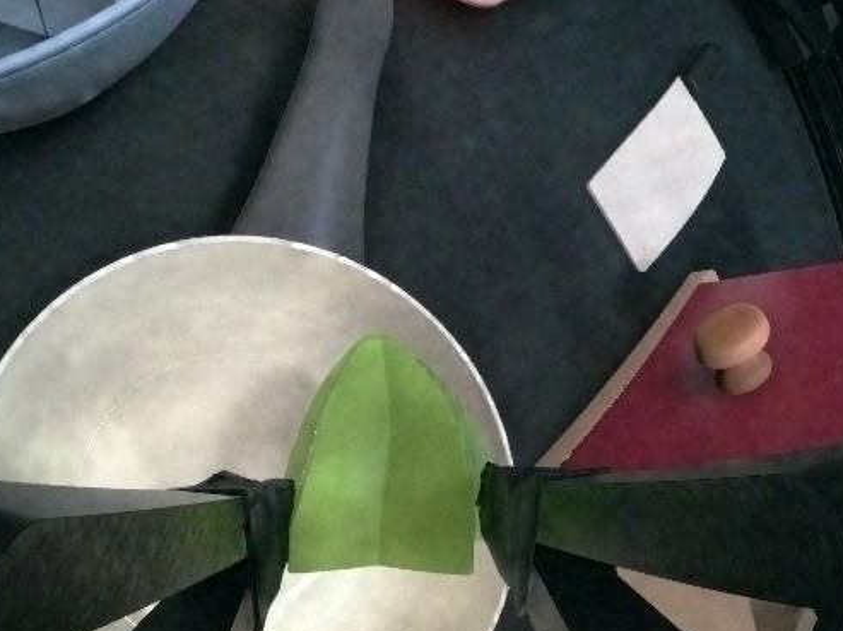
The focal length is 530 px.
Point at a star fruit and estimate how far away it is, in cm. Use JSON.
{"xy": [361, 445], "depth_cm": 9.1}
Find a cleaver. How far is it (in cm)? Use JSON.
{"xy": [640, 212], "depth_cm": 18.8}
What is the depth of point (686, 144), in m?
0.206
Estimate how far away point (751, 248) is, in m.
0.232
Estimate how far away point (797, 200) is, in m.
0.272
